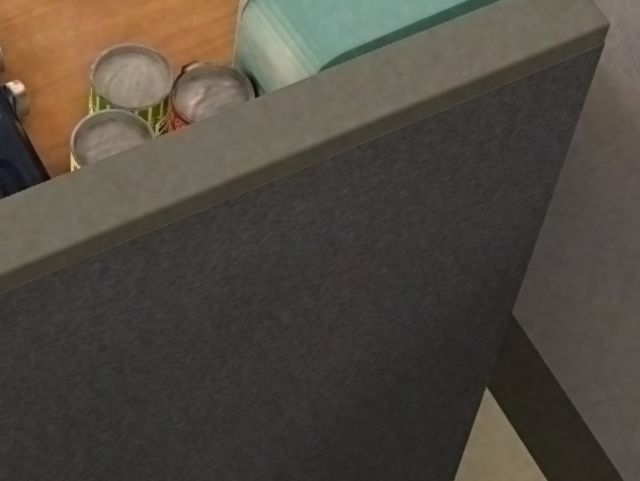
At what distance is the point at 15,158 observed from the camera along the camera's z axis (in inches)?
61.87

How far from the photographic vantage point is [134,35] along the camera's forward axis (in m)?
1.70

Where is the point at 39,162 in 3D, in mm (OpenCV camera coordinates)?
(-208, -58, 1574)

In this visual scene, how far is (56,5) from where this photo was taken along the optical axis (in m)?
1.71

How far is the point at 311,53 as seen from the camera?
1.53 metres

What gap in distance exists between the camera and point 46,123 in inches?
64.81

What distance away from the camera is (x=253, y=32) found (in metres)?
1.56

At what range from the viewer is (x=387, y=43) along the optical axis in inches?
60.73

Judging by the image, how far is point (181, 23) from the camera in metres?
1.71

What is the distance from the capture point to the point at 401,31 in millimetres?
1540

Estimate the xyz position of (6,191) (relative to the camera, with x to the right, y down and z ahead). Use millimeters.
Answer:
(-230, -36, 1557)
